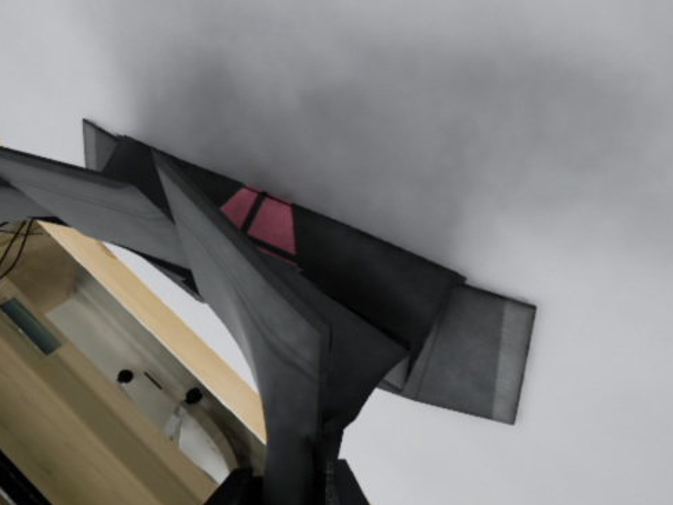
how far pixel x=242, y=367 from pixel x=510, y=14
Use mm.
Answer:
379
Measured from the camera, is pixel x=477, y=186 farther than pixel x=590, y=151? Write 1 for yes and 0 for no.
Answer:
1
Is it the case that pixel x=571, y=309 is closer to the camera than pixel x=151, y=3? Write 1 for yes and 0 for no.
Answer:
1
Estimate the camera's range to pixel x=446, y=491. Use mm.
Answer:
409
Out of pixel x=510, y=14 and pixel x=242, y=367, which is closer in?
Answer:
pixel x=510, y=14
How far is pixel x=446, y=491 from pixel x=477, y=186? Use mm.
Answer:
270
